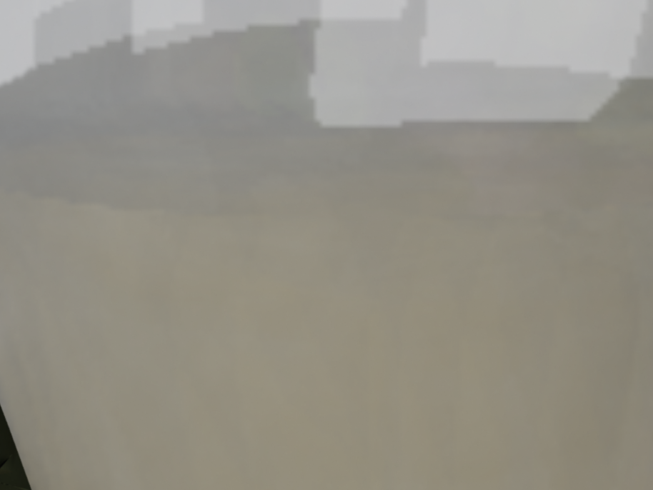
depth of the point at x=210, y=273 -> 33 mm
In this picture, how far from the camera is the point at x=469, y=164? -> 29 mm
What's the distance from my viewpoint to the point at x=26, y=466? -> 52 mm
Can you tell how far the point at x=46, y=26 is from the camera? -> 34 mm
